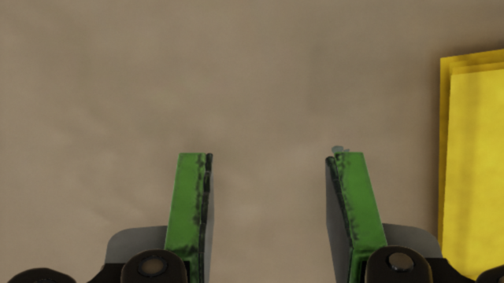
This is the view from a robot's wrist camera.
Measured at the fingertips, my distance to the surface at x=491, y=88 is 3 inches.
